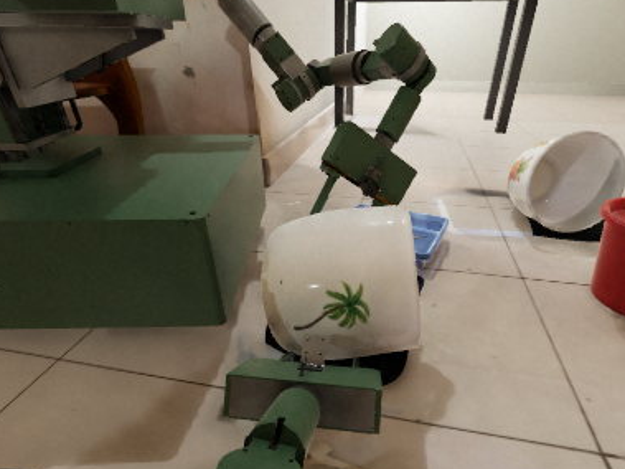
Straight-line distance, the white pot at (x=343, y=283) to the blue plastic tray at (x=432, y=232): 0.578 meters.
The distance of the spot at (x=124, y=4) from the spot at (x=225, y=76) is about 0.691 meters.
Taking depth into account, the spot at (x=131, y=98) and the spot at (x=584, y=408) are 1.329 meters apart.
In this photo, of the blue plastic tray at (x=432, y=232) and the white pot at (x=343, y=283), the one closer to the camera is the white pot.
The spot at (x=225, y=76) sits 1.185 meters from the camera.
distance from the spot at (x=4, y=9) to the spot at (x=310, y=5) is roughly 1.502 meters
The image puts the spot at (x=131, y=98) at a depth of 1.161 meters.
